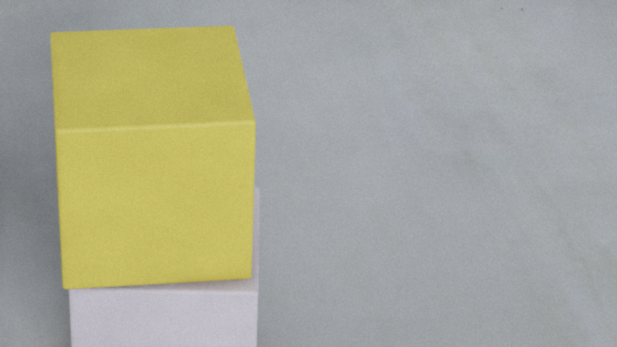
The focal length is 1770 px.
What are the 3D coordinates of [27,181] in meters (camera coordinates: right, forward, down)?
(-0.113, 0.714, 0.003)

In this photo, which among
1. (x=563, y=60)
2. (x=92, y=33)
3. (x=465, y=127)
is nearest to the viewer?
(x=92, y=33)

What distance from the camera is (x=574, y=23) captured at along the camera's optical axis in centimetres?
84.2

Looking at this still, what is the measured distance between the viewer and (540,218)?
0.707 m

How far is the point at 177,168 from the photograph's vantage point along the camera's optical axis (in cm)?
53.9

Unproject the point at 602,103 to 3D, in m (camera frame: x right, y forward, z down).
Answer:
(0.129, 0.782, -0.031)

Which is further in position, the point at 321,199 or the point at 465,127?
the point at 465,127

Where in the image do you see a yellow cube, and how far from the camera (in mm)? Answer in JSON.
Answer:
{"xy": [125, 150], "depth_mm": 533}

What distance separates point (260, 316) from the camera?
0.648 metres

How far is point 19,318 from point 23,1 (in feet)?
0.786

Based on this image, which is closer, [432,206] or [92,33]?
[92,33]

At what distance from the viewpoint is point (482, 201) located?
2.348 feet

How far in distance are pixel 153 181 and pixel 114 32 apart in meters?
0.061

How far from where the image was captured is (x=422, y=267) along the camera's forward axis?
677 millimetres

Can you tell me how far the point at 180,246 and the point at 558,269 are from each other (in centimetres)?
18.4

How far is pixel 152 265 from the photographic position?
55.8 centimetres

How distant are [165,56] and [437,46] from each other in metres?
0.277

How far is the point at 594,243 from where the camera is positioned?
69.4 cm
